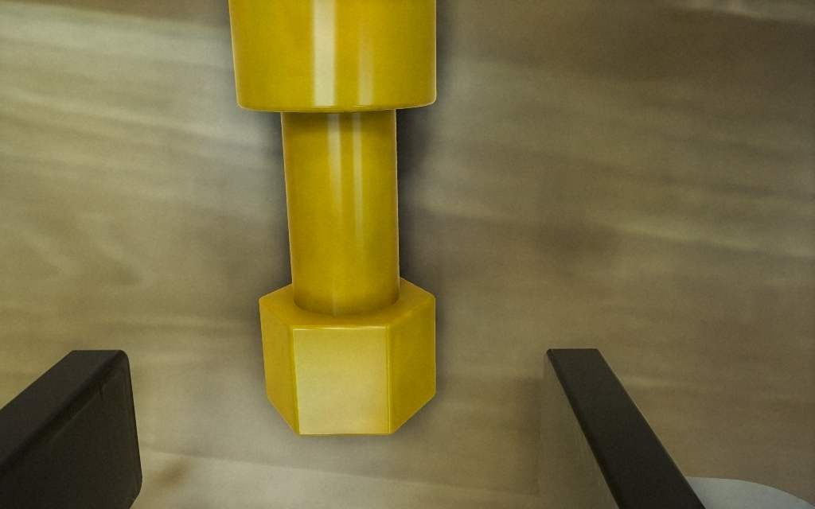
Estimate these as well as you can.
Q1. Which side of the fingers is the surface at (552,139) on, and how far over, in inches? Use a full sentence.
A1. The side-to-side move that centers the gripper on the surface at (552,139) is 1.3 inches right.

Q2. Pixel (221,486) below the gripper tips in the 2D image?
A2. Yes.

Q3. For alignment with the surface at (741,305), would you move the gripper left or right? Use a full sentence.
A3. To bring the tool in line with the surface at (741,305), nudge it right.

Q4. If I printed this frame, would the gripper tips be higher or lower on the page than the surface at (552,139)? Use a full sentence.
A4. The gripper tips are lower in the frame.

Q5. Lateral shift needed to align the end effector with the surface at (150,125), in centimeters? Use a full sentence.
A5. Compared with the fingertips, the surface at (150,125) sits off to the side by 3.4 centimeters left.

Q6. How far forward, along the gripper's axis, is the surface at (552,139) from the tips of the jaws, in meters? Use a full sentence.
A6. Along where the gripper points, the separation between its tips and the surface at (552,139) is 0.029 meters.

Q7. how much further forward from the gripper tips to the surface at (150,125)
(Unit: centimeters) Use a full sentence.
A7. Projected onto the approach axis, the distance from the fingertips to the surface at (150,125) comes to 2.9 centimeters.

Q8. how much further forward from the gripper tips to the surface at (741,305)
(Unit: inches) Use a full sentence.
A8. The approach-axis offset between the TCP and the surface at (741,305) is 1.2 inches.

